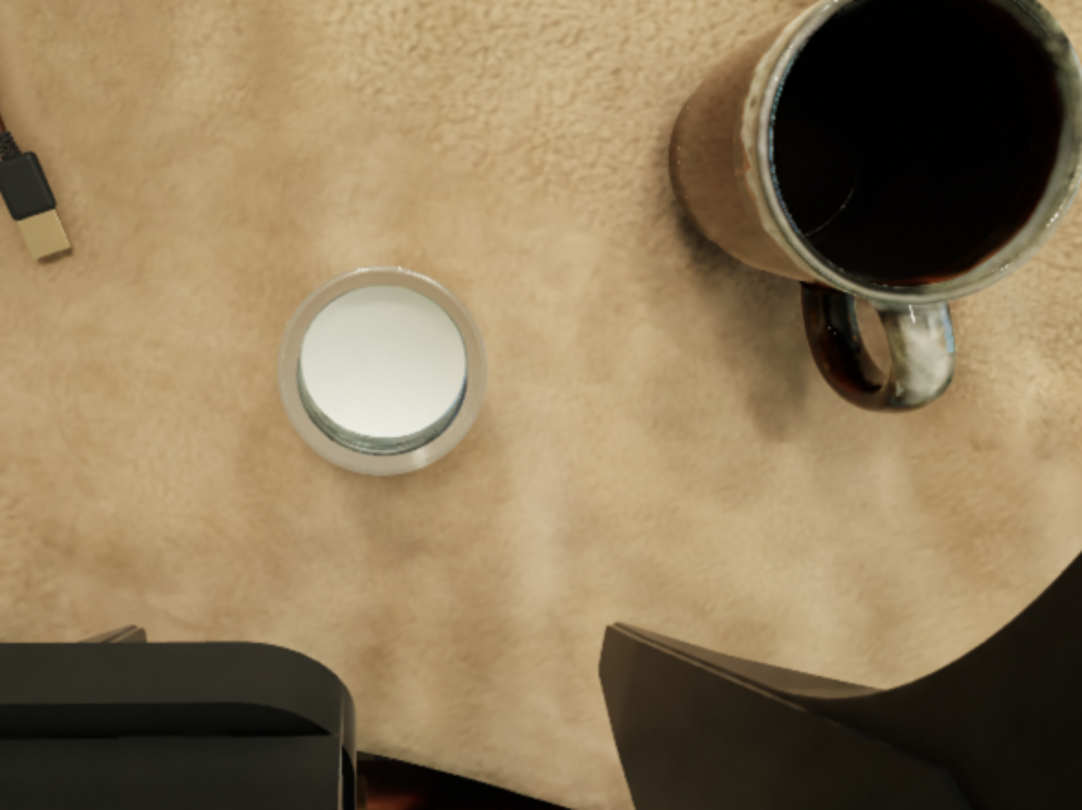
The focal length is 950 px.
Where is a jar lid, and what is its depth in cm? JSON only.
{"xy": [379, 340], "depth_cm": 23.7}
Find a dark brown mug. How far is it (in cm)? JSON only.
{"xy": [866, 190], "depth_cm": 28.2}
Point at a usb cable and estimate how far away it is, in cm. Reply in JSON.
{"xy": [37, 208], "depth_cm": 28.1}
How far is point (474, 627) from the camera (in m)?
0.30
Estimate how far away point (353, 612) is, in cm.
30.0
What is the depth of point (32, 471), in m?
0.29
